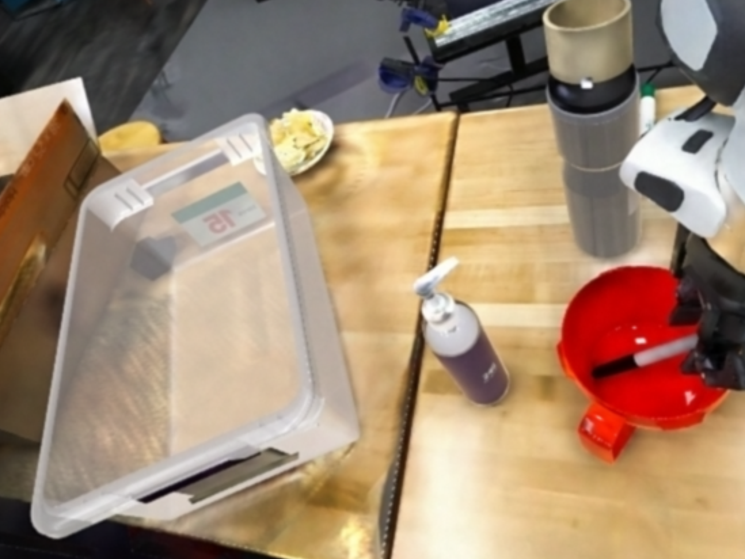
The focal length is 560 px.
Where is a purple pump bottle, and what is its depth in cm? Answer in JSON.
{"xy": [475, 380], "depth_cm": 49.7}
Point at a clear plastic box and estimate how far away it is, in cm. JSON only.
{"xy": [208, 364], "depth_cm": 70.2}
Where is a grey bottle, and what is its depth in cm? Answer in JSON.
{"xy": [592, 224], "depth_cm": 55.2}
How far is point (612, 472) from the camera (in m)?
0.483
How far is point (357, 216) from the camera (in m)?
0.771
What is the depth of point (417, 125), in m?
0.843
